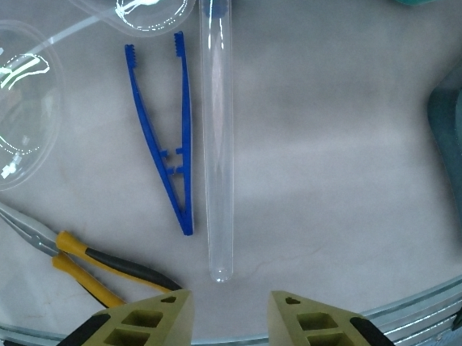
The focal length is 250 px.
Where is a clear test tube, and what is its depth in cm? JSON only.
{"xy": [221, 42], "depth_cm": 8.4}
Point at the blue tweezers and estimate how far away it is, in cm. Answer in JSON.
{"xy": [184, 216], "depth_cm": 12.3}
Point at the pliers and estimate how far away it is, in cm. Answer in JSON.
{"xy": [25, 227], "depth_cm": 12.5}
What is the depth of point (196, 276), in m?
0.149
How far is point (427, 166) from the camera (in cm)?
11.4
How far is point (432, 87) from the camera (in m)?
0.094
